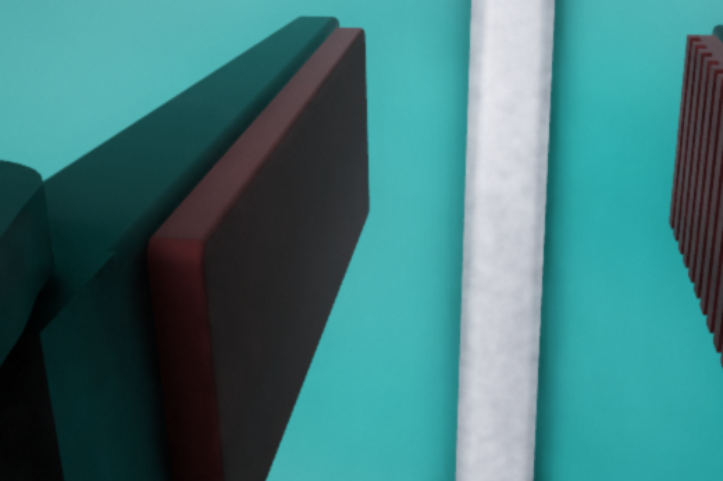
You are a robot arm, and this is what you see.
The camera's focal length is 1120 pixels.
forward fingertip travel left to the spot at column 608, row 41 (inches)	2.1
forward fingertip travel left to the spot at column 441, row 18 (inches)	2.1
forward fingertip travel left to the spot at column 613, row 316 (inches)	1.6
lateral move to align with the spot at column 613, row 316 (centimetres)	1.6 right
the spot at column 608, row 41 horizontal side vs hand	right
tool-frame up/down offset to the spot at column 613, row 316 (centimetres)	4.0 down
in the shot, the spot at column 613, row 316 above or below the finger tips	below
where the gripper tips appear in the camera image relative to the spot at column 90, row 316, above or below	above
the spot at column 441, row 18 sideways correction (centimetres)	1.2 left
